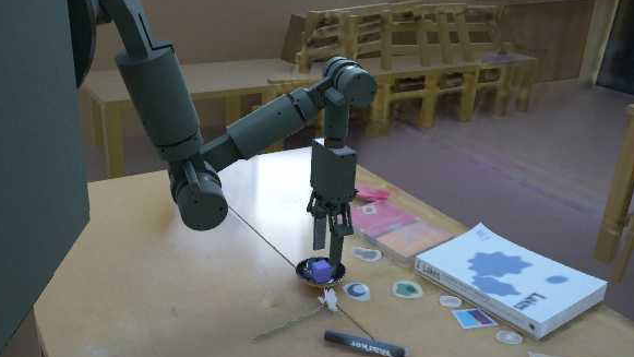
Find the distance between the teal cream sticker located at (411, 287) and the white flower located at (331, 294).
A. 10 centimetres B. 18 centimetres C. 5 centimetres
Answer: B
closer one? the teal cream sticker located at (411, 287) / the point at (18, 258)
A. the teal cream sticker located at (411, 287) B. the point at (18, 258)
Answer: B
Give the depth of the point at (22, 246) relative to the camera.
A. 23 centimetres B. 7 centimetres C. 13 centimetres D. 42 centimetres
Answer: D
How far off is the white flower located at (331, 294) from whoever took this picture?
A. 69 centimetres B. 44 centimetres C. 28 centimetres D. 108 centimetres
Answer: D
